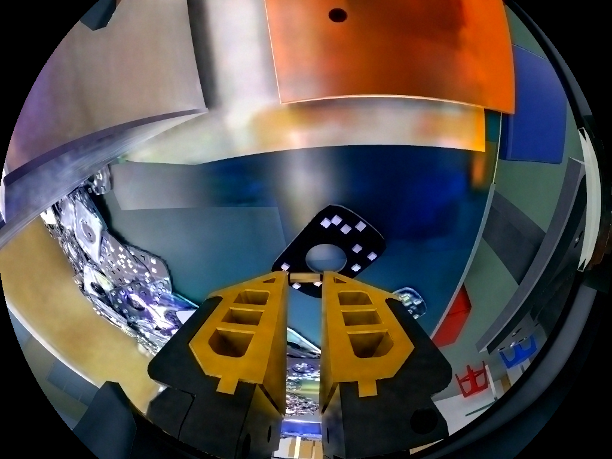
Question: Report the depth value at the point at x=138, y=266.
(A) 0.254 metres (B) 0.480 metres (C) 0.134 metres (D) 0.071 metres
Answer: (C) 0.134 metres

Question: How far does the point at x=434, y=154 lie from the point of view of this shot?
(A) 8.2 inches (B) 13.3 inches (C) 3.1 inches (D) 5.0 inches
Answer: (C) 3.1 inches

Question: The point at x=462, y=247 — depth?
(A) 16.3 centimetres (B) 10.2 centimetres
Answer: (B) 10.2 centimetres

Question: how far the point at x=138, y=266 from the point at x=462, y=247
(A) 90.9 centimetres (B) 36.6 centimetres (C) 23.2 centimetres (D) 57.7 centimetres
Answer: (C) 23.2 centimetres

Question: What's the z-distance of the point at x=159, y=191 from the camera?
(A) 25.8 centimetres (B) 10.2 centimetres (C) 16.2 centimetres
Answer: (B) 10.2 centimetres

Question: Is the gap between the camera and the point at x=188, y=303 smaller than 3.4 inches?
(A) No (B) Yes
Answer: (A) No

